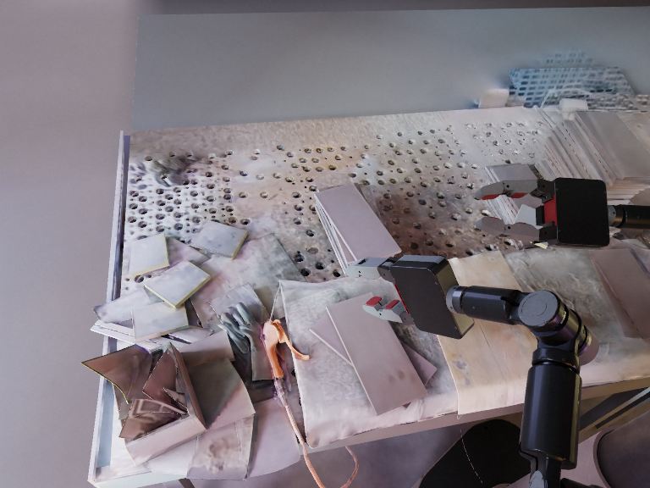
From where the picture was taken, the flat sheet near 228,406 is about 0.96m away.
The extra depth of the flat rectangular slab near 347,213 over the brown scrap box near 173,408 is 0.38m.
Between the surface at 193,436 and the surface at 307,111, the one more in the foreground is the surface at 193,436.
Measured from the camera, the surface at 251,54 sits behind the surface at 223,118 by 0.30m.
The surface at 218,263 sits 1.21m from the camera.
Measured in 3D, the distance from the brown scrap box near 173,408 to the surface at 223,118 is 1.10m.
